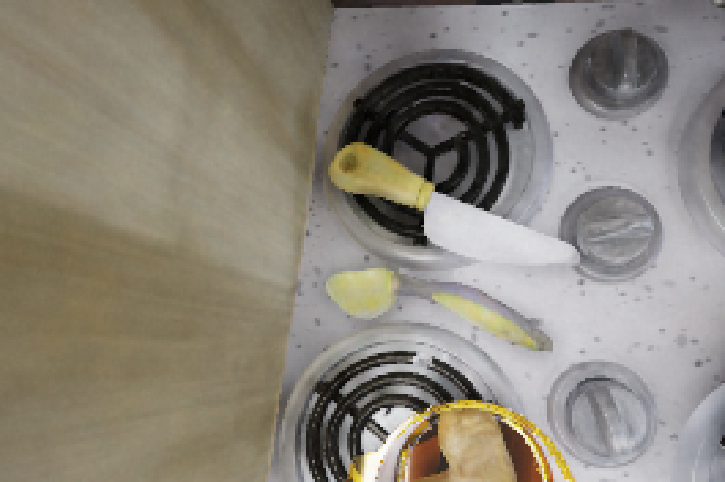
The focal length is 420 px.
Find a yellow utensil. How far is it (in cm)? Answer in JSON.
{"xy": [367, 286], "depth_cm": 24.3}
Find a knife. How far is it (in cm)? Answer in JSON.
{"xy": [373, 168], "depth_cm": 22.0}
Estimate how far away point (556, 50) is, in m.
0.249
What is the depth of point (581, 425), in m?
0.206
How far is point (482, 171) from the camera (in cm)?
22.6
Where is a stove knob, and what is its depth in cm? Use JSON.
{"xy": [608, 245], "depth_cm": 21.7}
